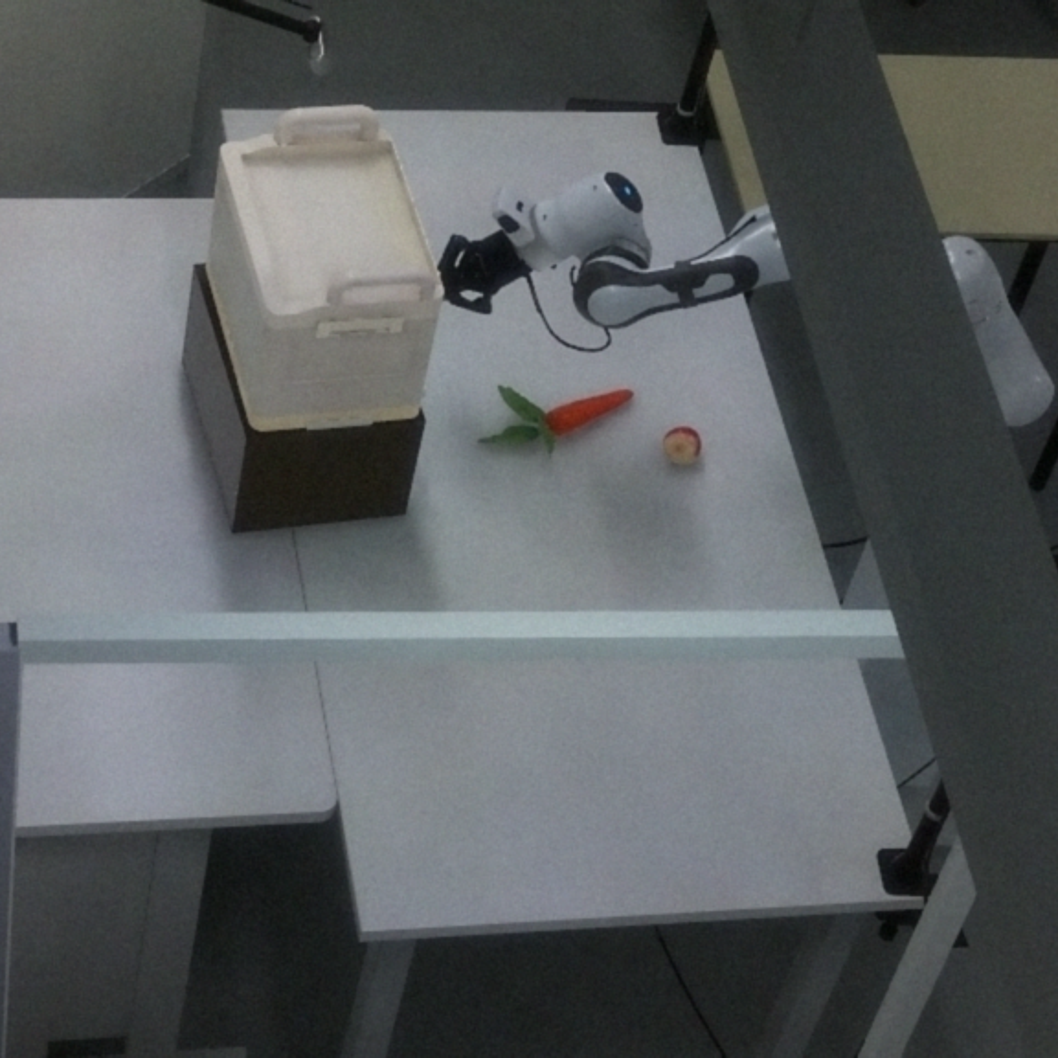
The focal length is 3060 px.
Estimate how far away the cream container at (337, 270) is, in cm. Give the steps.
Actual span ~ 44.7 cm
Opposite edges: (279, 117), (365, 424)
Span in the image = sqrt((365 - 279)**2 + (424 - 117)**2) = 319 px
Depth = focal length * actual span / span in the image = 3060 * 44.7 / 319 = 428.8 cm
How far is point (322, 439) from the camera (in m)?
4.335
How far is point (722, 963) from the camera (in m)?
5.012
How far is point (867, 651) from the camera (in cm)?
282.9
